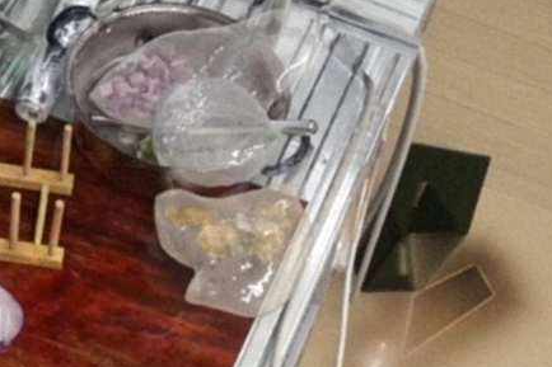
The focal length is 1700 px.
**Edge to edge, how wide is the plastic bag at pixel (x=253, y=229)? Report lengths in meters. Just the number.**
0.16

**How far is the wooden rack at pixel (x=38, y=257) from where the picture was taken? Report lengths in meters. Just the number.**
1.94

